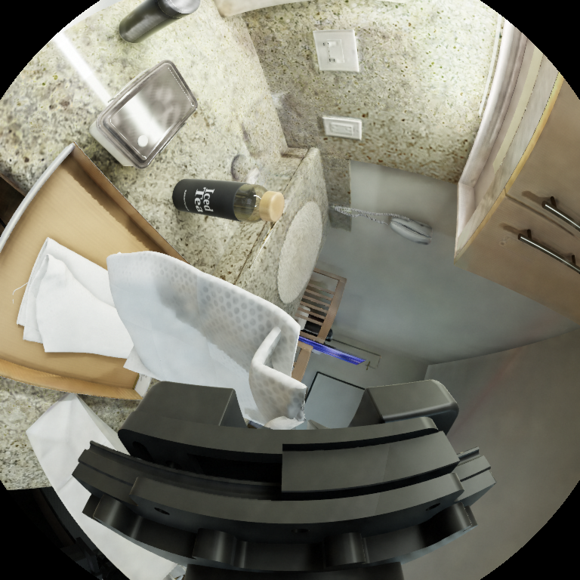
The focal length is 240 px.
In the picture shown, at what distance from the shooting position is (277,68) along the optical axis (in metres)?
0.448

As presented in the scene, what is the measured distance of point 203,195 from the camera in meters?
0.380

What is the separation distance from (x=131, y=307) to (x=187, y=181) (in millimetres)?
297

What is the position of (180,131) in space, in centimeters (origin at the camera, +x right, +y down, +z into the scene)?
(-21.4, -31.1, 36.4)

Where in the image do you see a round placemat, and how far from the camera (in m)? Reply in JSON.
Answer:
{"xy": [291, 277], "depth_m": 0.841}

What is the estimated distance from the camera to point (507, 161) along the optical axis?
23.8 centimetres

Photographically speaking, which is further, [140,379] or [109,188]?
[140,379]

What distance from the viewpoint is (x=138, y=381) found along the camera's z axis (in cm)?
44.4

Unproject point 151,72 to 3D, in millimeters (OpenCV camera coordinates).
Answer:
(-199, -313, 198)

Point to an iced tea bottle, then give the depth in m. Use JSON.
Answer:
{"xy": [196, 201], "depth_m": 0.390}

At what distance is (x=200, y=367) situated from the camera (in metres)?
0.234

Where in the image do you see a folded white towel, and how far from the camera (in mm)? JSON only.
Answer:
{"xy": [98, 282], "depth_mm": 298}

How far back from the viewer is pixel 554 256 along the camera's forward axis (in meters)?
0.237

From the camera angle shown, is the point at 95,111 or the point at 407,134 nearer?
the point at 95,111

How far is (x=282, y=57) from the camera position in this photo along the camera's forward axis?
41.2 centimetres

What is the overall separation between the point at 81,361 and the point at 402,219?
1080mm

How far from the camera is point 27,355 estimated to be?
19.8cm

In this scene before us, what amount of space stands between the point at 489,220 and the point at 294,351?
43.2 centimetres

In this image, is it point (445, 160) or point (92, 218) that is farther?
point (445, 160)

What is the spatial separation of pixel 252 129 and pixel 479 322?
5.953 feet

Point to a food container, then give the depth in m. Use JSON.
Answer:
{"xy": [140, 125], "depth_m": 0.235}
